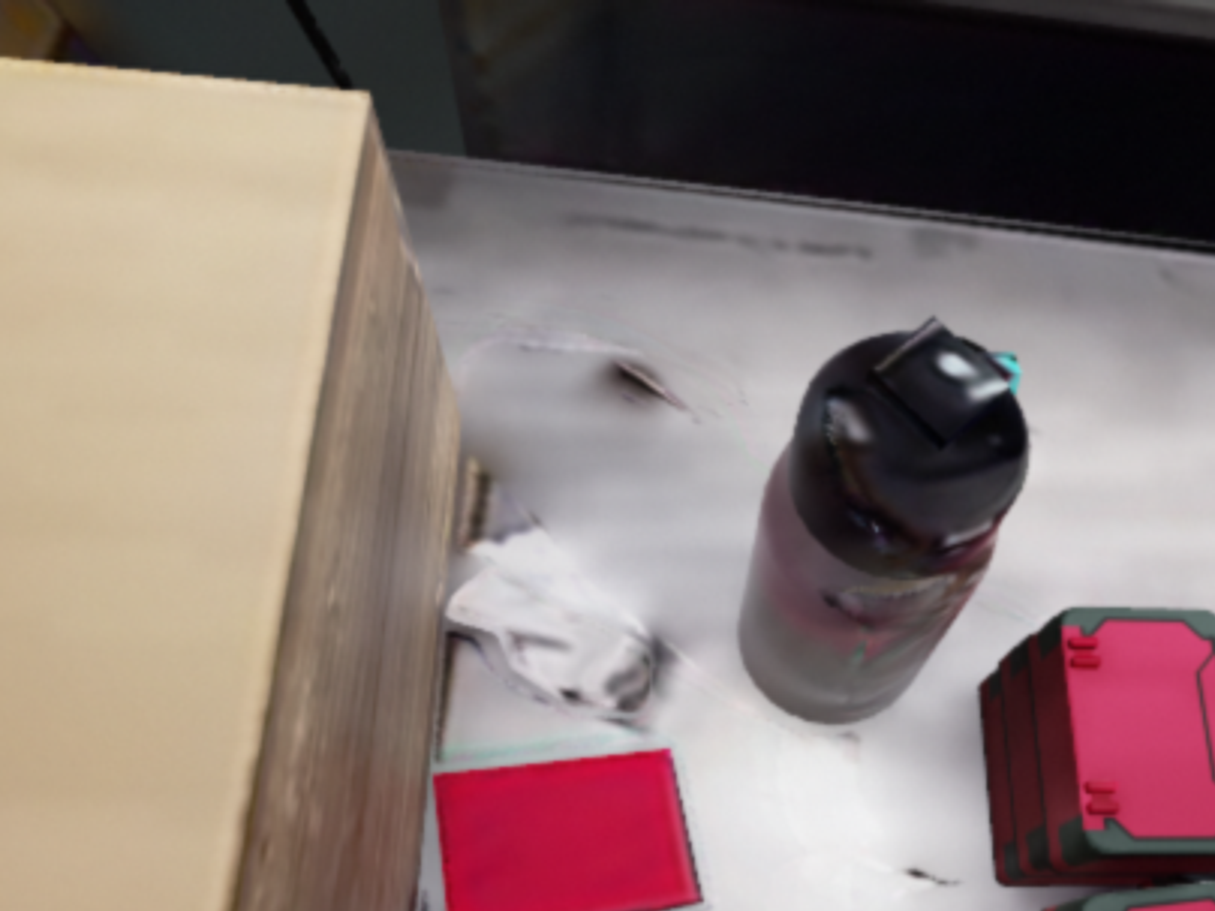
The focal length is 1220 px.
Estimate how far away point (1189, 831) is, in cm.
46.6
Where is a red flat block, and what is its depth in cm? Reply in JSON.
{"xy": [584, 849], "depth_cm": 55.9}
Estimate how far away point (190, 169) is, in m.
0.406
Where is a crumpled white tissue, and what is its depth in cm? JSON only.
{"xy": [554, 644], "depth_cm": 57.9}
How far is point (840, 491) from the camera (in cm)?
41.1
